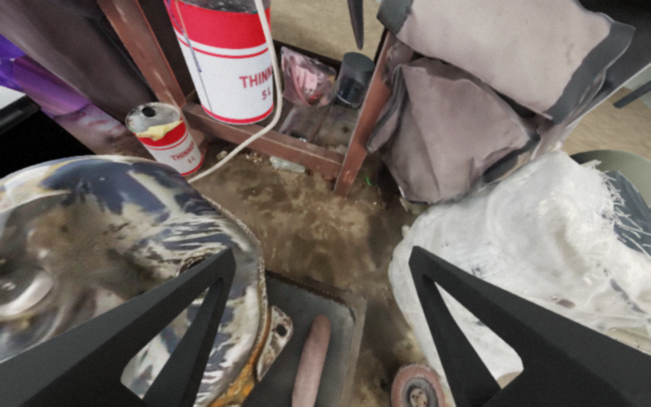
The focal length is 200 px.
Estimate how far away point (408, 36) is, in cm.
20.8
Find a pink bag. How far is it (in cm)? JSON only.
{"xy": [303, 80], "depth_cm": 56.3}
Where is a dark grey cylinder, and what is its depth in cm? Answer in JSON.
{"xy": [350, 80], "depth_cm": 59.2}
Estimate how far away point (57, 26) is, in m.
0.354
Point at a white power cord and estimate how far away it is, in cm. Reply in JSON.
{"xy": [263, 13], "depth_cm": 21.6}
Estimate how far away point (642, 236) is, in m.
0.284
